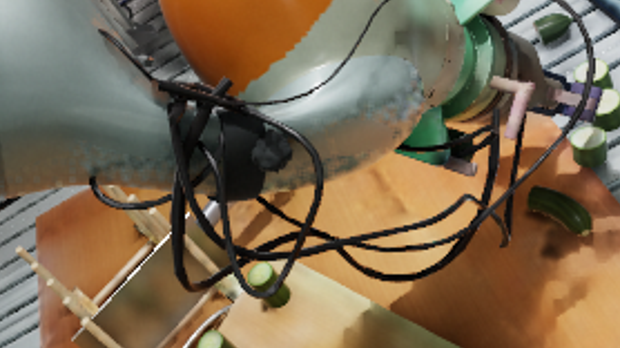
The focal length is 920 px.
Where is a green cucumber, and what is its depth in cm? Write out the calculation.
Location: (567, 215)
Edge pixels: (530, 191), (592, 226)
Size in pixels = sqrt((592 - 530)^2 + (226 - 191)^2) = 71 px
Real size ≈ 6.4 cm
Distance = focal length * real size / size in pixels = 920 * 6.4 / 71 = 82.9 cm
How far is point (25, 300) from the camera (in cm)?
112.6
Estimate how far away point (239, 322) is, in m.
0.898
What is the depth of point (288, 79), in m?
0.492
